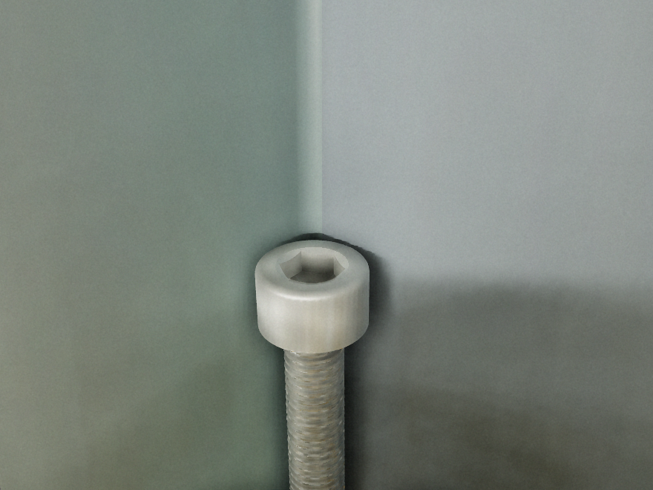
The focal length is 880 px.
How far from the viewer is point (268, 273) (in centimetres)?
9.4

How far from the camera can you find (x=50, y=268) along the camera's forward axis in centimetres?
8.2

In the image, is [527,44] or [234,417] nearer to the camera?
[527,44]

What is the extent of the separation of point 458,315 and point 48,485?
0.046 m

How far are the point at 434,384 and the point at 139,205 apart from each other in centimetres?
3.8

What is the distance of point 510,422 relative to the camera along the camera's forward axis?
0.093 metres

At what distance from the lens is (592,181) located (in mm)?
79

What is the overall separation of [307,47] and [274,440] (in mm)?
49

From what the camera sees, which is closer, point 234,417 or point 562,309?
point 562,309

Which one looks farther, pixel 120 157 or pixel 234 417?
pixel 234 417

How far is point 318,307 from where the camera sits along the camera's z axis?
91 millimetres

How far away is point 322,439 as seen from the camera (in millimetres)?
103

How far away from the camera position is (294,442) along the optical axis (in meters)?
0.105

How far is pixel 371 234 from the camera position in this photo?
0.321 ft

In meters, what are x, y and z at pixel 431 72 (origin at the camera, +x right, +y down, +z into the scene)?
(0.010, -0.017, 0.086)

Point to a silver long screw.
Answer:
[303,280]

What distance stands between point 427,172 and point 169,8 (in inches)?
1.19

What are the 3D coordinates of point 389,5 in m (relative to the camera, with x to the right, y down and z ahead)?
(0.006, -0.024, 0.087)
